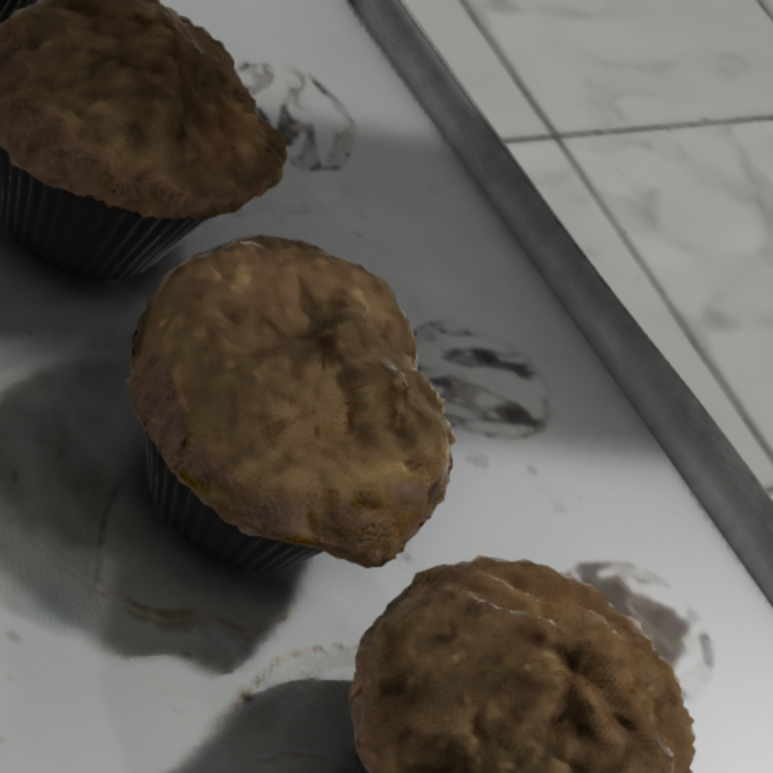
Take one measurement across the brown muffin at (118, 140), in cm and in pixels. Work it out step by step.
True size ~ 6.9 cm
Edge pixels: (31, 4), (182, 239)
Size in pixels = sqrt((182 - 31)**2 + (239 - 4)**2) = 279 px
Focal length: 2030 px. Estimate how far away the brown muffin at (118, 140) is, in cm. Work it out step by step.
Distance from the camera = focal length * true size / size in pixels = 2030 * 6.9 / 279 = 50.2 cm
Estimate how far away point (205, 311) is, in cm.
46.3
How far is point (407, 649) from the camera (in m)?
0.419
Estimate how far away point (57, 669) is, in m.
0.448
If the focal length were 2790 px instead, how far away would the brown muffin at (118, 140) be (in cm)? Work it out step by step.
Distance from the camera = focal length * true size / size in pixels = 2790 * 6.9 / 279 = 69.0 cm
